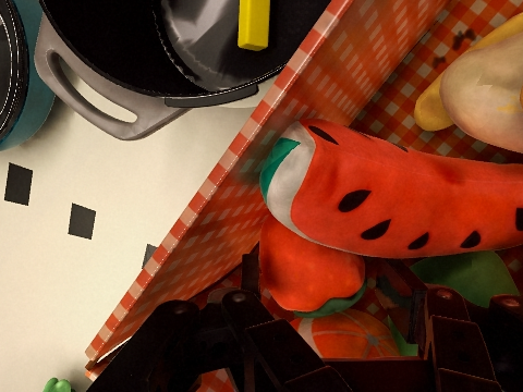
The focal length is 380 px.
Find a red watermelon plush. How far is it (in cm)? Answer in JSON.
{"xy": [345, 194], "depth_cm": 12.0}
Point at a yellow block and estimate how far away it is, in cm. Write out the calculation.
Pixel: (259, 17)
Edge pixels: (238, 24), (268, 25)
Size in pixels = √((268 - 238)² + (25 - 24)²) = 30 px
Real size ≈ 1.4 cm
Distance = focal length · real size / size in pixels = 380 · 1.4 / 30 = 17.7 cm
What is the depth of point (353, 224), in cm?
13.0
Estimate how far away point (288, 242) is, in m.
0.166
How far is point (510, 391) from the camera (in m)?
0.114
